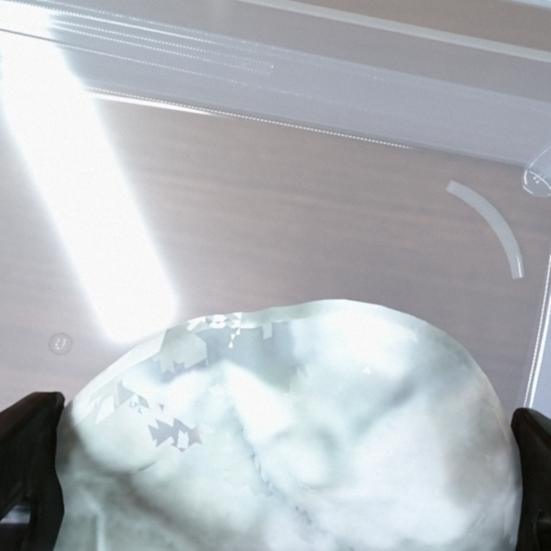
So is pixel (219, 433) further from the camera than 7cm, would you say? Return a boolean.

True

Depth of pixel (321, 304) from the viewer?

9.0cm.

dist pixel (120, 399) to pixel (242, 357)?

1.8cm.

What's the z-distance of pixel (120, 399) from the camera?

8.7cm.

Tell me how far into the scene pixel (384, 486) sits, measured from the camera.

8.1cm.

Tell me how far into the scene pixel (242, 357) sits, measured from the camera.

8.6cm.

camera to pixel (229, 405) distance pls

8.8cm.

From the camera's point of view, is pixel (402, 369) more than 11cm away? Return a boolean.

False

